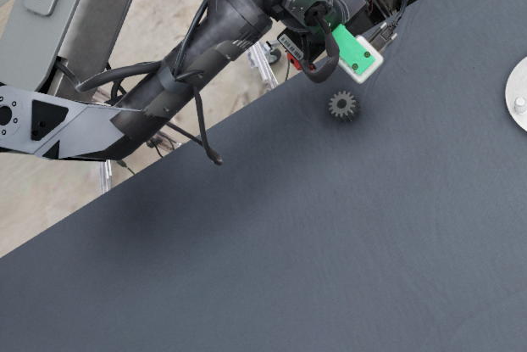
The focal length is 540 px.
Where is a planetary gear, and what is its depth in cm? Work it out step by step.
Location: (334, 108)
Edge pixels: (334, 94), (352, 116)
Apparent size = √((352 − 334)² + (116 − 94)²) = 28 px
Actual size ≈ 4.4 cm
Distance = focal length × actual size ÷ apparent size = 540 × 4.4 ÷ 28 = 84.9 cm
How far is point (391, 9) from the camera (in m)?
1.472
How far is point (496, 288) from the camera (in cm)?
64.8
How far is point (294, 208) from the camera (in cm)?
78.6
